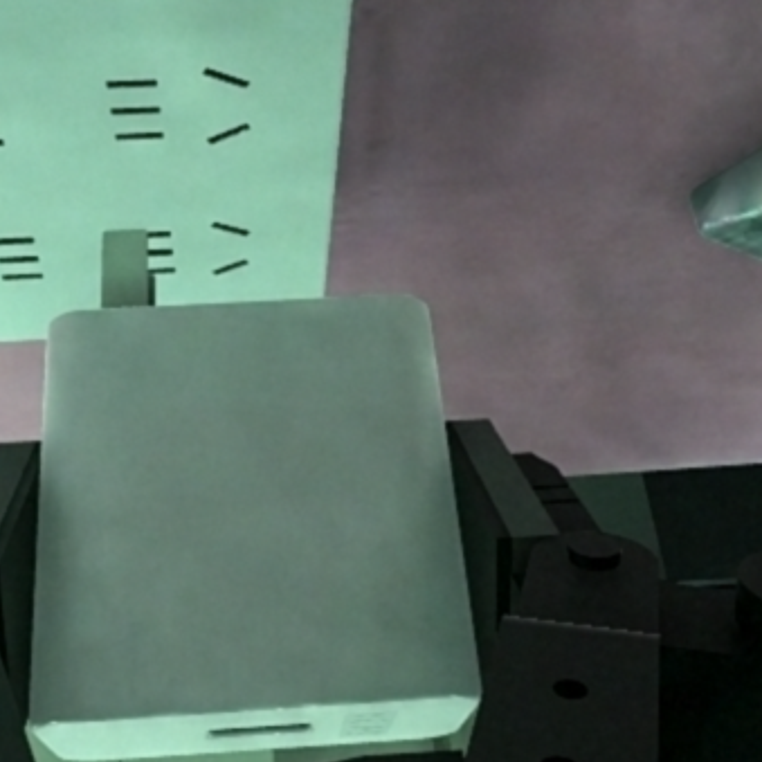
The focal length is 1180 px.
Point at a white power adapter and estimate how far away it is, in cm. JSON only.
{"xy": [331, 599], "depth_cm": 13.2}
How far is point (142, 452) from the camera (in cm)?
14.0
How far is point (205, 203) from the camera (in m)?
0.210
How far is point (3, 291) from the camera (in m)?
0.230
